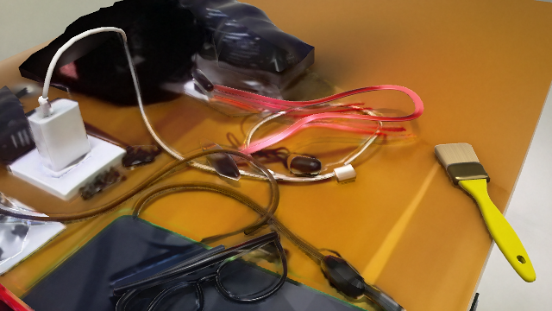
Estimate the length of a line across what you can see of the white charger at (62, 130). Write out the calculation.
Actual span ≈ 5.2 cm
Opposite edges: (34, 140), (83, 123)
Span in pixels = √((83 - 34)² + (140 - 123)²) = 52 px
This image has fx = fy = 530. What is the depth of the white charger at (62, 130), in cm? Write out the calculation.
Distance from the camera = focal length · actual span / span in pixels = 530 · 5.2 / 52 = 53.0 cm
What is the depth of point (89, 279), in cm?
46.1
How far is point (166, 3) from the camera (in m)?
0.953
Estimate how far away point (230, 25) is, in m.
0.840
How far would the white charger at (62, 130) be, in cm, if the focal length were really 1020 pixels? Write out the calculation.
Distance from the camera = focal length · actual span / span in pixels = 1020 · 5.2 / 52 = 102.0 cm
